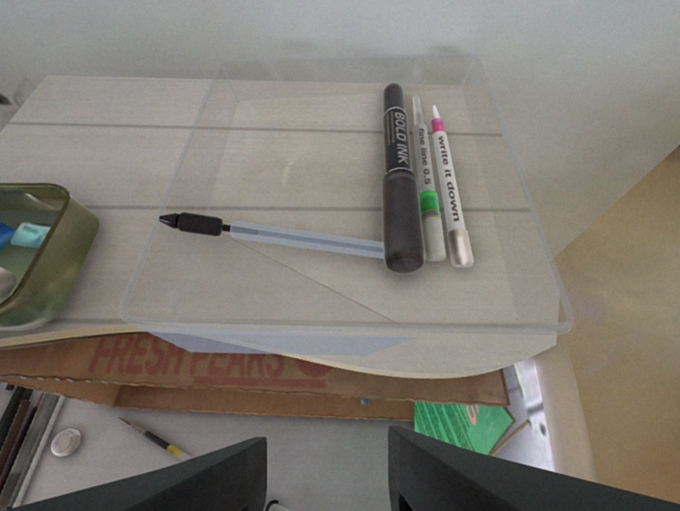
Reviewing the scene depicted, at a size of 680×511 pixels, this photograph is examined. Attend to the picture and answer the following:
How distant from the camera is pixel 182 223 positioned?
0.459 feet

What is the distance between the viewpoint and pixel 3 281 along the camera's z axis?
0.427 feet

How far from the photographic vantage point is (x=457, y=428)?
0.673ft

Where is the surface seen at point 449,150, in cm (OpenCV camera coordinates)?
(6.7, -6.4, 19.8)

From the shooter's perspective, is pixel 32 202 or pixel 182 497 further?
pixel 32 202

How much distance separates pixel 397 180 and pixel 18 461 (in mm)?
360

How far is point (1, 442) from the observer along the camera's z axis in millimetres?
268

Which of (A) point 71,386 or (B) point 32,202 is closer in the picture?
(B) point 32,202

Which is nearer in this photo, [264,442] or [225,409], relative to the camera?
[264,442]

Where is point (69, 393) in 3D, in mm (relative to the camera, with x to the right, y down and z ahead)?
(-193, 98, 236)

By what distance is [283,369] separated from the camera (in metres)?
0.174

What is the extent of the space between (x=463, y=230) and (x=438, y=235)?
0.014 meters

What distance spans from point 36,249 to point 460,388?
0.230m

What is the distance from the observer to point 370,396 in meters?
0.166

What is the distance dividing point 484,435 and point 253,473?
0.521 ft

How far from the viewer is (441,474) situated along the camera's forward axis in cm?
3.8

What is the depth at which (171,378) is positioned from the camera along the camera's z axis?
17.3cm

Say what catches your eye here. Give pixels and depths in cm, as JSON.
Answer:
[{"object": "white pen", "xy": [459, 242], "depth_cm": 16.2}, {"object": "thick black marker", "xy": [404, 189], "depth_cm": 16.0}, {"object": "clear plastic tray", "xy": [171, 271], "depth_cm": 15.2}, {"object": "small whitish disc", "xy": [70, 443], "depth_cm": 26.5}, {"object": "black tipped clear pen", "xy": [213, 229], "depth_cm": 14.2}]
